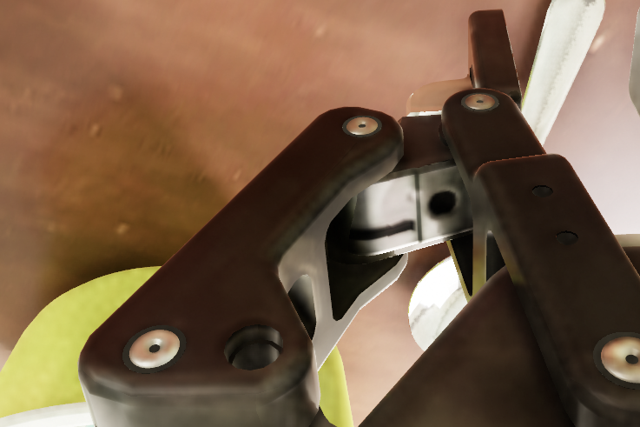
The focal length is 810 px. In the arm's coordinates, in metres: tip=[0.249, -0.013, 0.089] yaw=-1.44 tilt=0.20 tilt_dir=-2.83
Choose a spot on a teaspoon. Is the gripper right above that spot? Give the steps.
Teaspoon: pixel (566, 24)
Where the gripper would land: (552, 6)
Error right in the picture: about 0.003 m
Error up in the picture: about -0.005 m
Picture right, in the arm's axes = (cos(yaw), sin(yaw)) = (cos(-1.44), sin(-1.44)) = (0.130, -0.991)
Picture up, in the arm's axes = (-sin(yaw), cos(yaw)) = (0.991, 0.130)
Move = error right * picture right + error up * picture up = 0.003 * (0.130, -0.991) + (-0.005) * (0.991, 0.130) = (-0.005, -0.004) m
New position = tip + move = (0.249, -0.013) + (-0.005, -0.004) = (0.244, -0.017) m
Distance to move = sqrt((-0.005)^2 + (-0.004)^2) = 0.006 m
Lined up (within 0.02 m)? 0.006 < 0.02, so yes
